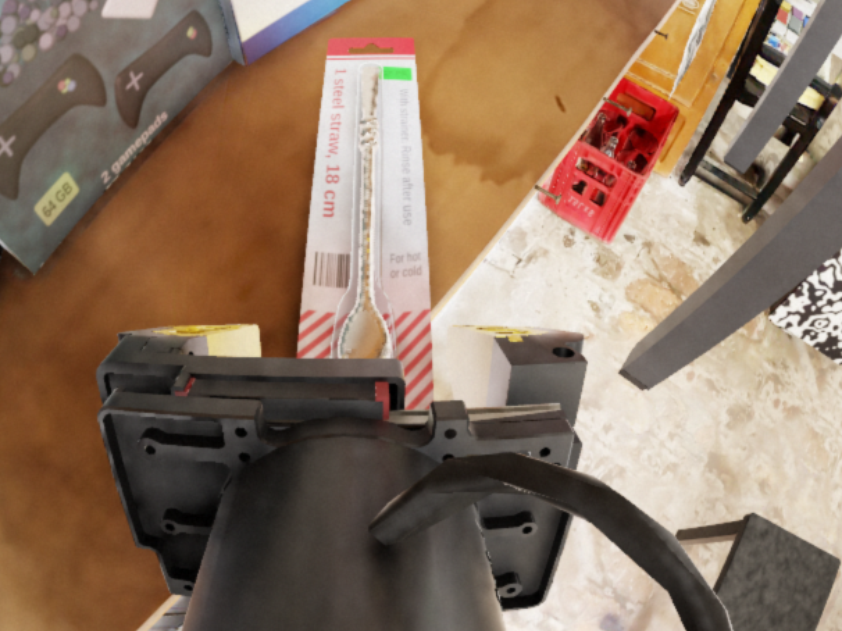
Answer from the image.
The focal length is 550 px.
### From the wrist camera view, is the teal game controller box at pixel 97,29 on the gripper's left side? Answer yes or no.
yes

### right shift needed to reach the metal straw at pixel 391,299? Answer yes or no.
yes

### Distance, please: fingertips to the spot at pixel 313,92. Give it in cm.
around 16.1 cm

### What is the lateral distance, with direction, from the gripper tips to the spot at pixel 267,230 (cm)?
left: 4.1 cm

### How far in front of the tool tip does the metal straw at pixel 391,299 sit along the tool axis, ignoring sideways offset (cm)?
around 3.5 cm

### How should the TCP move vertically in its camera image, up or down, to point straight at the spot at pixel 267,230?
up

